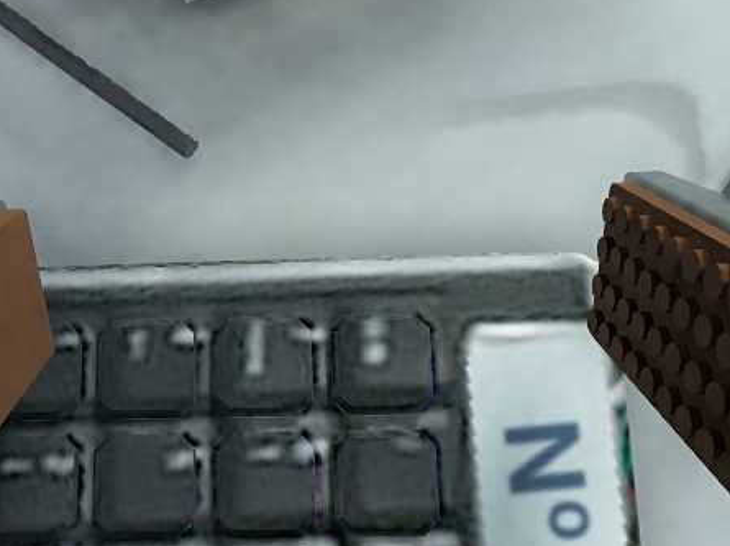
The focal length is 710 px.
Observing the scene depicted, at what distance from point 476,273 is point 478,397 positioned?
0.021m

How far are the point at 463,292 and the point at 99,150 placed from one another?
0.077 meters

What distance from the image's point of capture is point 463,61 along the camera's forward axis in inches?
5.82

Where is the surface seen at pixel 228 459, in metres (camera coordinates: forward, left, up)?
(0.108, 0.022, -0.030)

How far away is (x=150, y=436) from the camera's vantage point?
4.30 inches

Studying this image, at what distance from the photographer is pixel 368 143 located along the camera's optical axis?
14.2cm

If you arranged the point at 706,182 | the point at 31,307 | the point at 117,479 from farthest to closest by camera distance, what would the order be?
1. the point at 706,182
2. the point at 117,479
3. the point at 31,307

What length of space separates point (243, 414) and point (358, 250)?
0.135 feet

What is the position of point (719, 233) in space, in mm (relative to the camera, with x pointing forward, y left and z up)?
(69, -32, 3)

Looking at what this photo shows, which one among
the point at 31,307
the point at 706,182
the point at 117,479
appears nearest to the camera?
the point at 31,307

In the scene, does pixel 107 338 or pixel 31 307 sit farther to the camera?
pixel 107 338

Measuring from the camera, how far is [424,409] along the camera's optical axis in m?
0.116

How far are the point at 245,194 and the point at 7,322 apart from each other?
67 mm

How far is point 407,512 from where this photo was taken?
0.108 m

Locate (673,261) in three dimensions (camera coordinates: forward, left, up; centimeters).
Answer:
(7.3, -3.0, 0.1)

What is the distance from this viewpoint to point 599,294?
9.1 cm

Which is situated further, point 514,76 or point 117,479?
point 514,76

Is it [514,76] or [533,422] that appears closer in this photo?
[533,422]

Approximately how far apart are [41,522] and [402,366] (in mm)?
63

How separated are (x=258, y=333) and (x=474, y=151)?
2.31 inches

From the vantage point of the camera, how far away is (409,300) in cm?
12.0

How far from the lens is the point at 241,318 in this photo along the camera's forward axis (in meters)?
0.115

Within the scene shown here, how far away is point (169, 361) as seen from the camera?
0.112 metres
